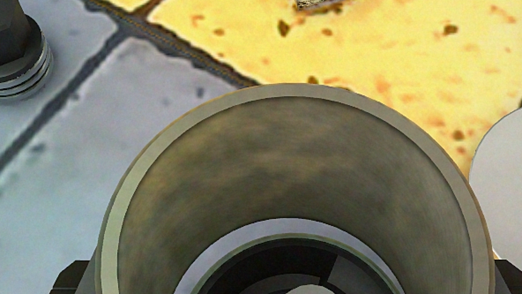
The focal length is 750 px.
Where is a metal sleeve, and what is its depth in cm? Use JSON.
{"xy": [208, 179], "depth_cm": 16.5}
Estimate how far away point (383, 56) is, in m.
0.303
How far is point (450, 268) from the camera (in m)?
0.146
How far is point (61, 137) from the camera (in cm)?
28.3
